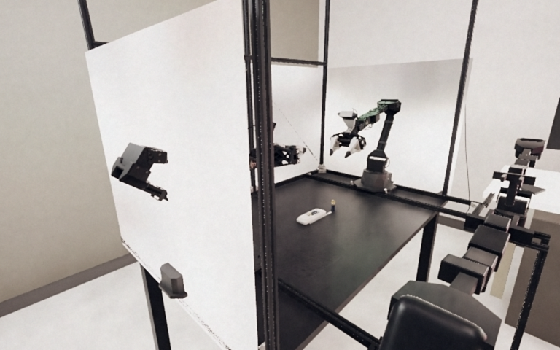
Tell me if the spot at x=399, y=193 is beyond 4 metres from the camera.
no
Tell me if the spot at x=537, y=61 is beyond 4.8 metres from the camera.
no
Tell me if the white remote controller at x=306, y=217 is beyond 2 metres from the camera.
no
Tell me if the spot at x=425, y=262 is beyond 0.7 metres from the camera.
yes
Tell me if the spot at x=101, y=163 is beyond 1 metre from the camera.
yes
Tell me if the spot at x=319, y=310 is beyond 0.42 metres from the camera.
yes
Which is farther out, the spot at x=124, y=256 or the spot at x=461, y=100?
the spot at x=124, y=256
